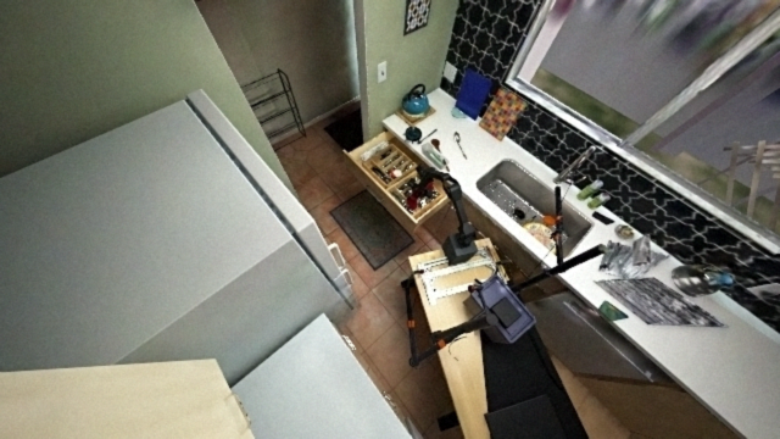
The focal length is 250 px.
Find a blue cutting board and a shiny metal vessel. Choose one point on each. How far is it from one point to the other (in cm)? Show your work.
Blue cutting board: at (471, 85), depth ≈ 187.7 cm
Shiny metal vessel: at (686, 278), depth ≈ 141.2 cm
Difference in the image plane ≈ 170.0 cm
Depth difference = 187.7 − 141.2 = 46.5 cm
Distance = √(difference in the image plane² + depth difference²) = √(170.0² + 46.5²) = 176.2 cm
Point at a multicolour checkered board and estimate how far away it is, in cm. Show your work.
Position in the image: (495, 112)
Edges: (489, 106), (514, 122)
Span in the image = √((514 − 489)² + (122 − 106)²) = 30 px
Real span ≈ 21.9 cm
Distance from the camera = focal length × real span ÷ span in the image = 250 × 21.9 ÷ 30 = 182.5 cm
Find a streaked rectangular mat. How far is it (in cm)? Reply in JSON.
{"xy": [672, 305], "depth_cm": 139.7}
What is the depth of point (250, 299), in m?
0.771
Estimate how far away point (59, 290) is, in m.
0.614
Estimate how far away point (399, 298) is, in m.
2.255
